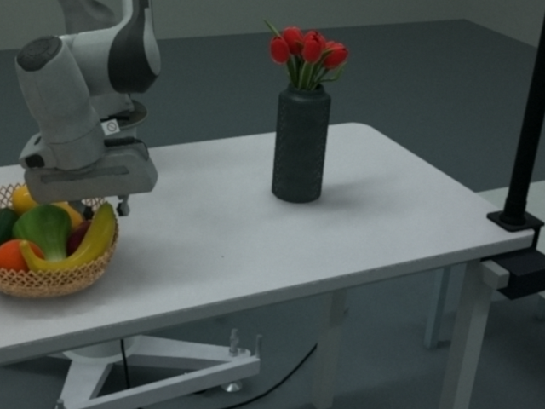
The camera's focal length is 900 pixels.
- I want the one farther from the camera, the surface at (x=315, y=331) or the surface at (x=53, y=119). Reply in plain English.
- The surface at (x=315, y=331) is deeper.
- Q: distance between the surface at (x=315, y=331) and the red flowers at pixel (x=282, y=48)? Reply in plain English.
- About 1.28 m apart.
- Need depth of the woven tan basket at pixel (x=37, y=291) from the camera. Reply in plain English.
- 1.28 m from the camera.
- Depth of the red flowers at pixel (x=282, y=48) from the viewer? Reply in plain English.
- That's 1.53 m.
